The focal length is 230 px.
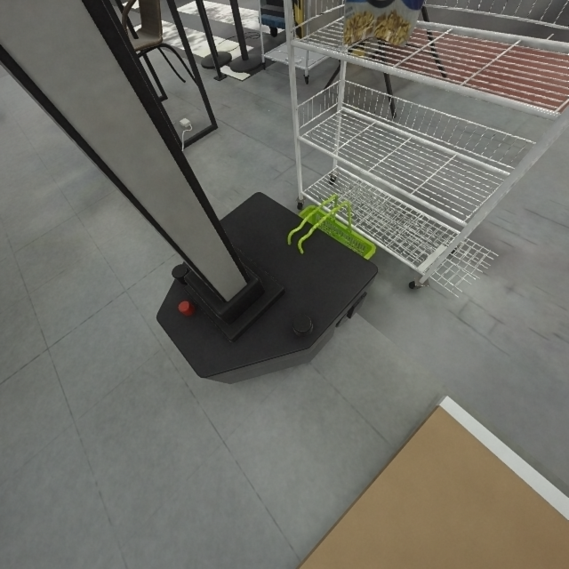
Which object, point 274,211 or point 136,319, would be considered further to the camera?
point 136,319

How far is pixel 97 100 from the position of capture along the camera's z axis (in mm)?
219

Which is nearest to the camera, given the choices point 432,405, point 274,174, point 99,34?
point 99,34

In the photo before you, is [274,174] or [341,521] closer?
[341,521]

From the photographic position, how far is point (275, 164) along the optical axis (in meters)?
1.426

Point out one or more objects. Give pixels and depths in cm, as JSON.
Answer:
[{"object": "green basket", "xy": [311, 218], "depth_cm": 102.3}, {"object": "rack", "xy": [520, 172], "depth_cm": 46.5}, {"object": "chair", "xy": [124, 20], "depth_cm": 140.6}]

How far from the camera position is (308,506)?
684mm

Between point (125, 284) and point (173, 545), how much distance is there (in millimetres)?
1014

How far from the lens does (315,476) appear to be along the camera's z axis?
71.3cm

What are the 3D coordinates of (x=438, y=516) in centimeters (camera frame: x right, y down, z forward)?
(42.1, 63.2, 62.5)

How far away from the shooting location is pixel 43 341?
1054 mm

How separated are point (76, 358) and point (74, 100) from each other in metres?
1.167

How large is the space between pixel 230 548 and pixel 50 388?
92.7cm

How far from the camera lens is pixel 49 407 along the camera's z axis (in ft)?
2.996

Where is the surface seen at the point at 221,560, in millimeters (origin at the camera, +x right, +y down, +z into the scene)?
(-179, 788, 654)

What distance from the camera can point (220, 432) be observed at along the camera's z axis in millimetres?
800

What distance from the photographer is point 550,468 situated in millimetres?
657

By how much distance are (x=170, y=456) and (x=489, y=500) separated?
966mm
